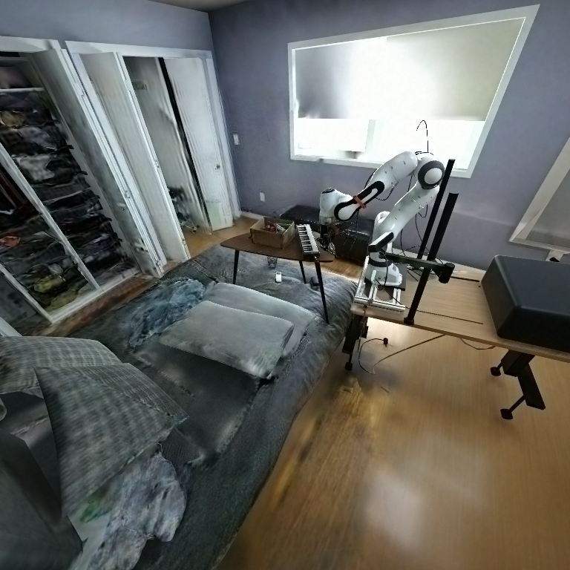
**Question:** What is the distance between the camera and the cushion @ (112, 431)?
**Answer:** 0.91 m

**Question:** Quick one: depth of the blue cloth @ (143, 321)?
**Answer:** 1.74 m

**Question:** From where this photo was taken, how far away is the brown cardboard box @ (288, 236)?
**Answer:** 1.59 m

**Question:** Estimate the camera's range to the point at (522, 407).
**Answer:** 1.67 m

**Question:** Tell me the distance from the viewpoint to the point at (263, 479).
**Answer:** 1.11 m

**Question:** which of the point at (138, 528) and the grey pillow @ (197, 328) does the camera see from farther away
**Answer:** the grey pillow @ (197, 328)

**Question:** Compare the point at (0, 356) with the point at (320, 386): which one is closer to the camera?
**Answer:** the point at (0, 356)

